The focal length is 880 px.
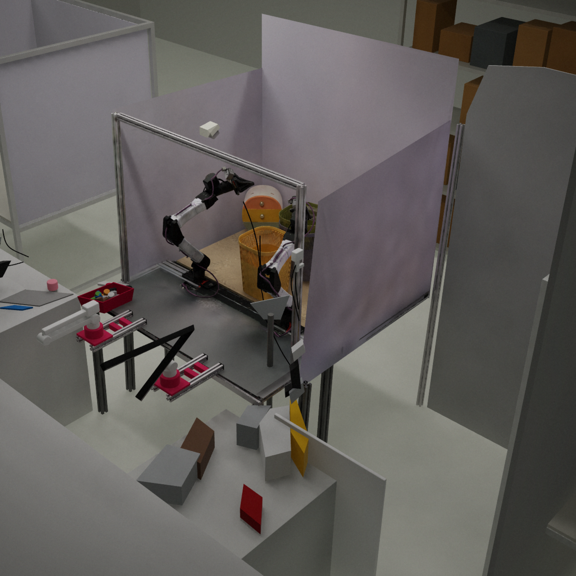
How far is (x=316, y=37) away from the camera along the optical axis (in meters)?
4.488

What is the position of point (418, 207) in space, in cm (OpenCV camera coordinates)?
(61.9, -38.4, 417.8)

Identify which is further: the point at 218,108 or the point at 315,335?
the point at 218,108

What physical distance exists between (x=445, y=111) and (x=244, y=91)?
3.938 ft

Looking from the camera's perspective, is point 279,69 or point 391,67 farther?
point 279,69

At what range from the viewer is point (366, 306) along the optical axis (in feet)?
13.552

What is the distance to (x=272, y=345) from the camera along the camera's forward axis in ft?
12.871

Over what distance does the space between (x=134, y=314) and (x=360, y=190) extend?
1329mm

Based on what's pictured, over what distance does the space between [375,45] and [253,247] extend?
1175 mm

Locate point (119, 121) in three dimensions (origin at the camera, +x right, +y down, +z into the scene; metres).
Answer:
(-0.796, -0.785, 4.143)

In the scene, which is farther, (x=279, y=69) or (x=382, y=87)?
(x=279, y=69)

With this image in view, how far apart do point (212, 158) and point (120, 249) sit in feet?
2.410

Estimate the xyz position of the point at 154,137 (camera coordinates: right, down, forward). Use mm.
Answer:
(-671, -755, 4411)

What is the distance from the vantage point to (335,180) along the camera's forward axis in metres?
4.779

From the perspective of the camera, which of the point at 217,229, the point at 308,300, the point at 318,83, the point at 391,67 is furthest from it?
the point at 217,229

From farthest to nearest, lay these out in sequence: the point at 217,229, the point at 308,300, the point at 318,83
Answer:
the point at 217,229 > the point at 318,83 > the point at 308,300

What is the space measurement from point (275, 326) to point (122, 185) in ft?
3.340

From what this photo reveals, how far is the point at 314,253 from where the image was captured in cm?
365.5

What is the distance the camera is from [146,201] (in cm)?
453.1

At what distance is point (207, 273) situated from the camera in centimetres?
469.5

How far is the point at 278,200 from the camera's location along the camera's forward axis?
16.372 ft

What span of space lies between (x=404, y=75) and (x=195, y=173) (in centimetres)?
124.3

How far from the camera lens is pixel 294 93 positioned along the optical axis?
4.747 meters
